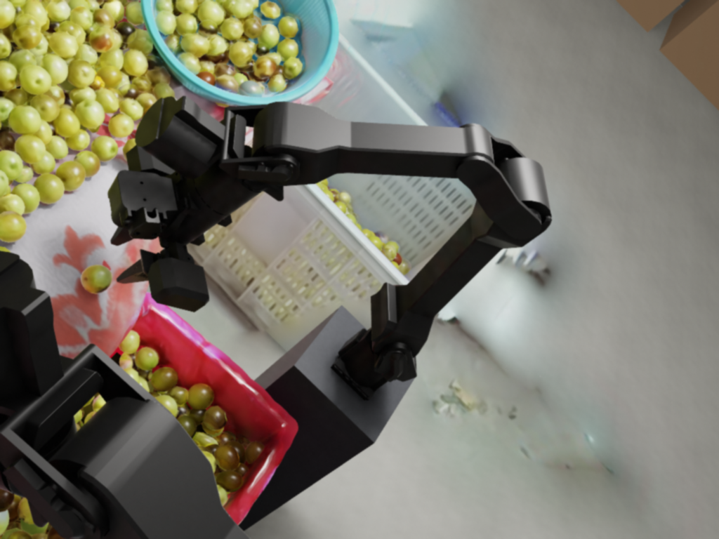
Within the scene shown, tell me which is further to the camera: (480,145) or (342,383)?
(342,383)

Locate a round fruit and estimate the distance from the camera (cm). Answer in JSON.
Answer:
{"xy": [96, 275], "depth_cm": 108.4}

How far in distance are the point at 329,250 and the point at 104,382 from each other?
1.031 m

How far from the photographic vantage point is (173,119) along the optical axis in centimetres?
91.1

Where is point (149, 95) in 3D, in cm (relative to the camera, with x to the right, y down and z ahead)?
(-27.1, -22.4, 128.1)

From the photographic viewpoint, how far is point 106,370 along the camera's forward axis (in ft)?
1.754

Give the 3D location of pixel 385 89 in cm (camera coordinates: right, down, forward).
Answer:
(4.7, -32.0, 176.6)

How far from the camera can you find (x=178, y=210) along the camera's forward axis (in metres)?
0.983

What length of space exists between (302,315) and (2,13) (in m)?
0.738

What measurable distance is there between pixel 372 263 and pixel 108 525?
104.6cm

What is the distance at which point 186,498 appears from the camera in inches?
20.19

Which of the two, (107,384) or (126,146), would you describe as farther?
(126,146)

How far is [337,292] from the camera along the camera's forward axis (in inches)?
63.13

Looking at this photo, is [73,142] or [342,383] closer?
[73,142]

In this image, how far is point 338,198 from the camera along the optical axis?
6.119 ft

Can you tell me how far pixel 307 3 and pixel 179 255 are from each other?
546 millimetres

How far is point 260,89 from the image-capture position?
4.401 ft

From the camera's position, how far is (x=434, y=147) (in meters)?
0.946
